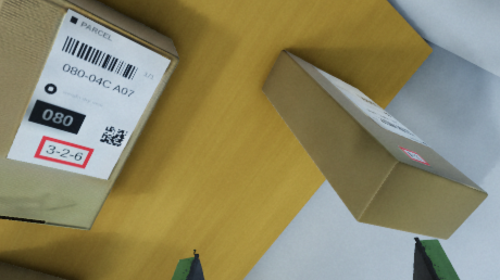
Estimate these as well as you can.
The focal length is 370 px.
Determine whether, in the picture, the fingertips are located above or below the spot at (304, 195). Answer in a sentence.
In the picture, the fingertips are below the spot at (304, 195).
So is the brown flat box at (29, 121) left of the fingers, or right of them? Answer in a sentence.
In this image, the brown flat box at (29, 121) sits on the gripper's left.
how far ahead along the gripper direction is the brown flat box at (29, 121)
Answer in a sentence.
The fingertips would draw even with the brown flat box at (29, 121) after a forward move of 13.8 centimeters.
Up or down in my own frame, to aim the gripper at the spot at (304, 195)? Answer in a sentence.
To aim directly at the spot at (304, 195), the end effector must shift, in its own frame, down.
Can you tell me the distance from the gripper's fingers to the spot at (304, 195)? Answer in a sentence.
Measured from the fingertips, the spot at (304, 195) is 36.8 centimeters away.
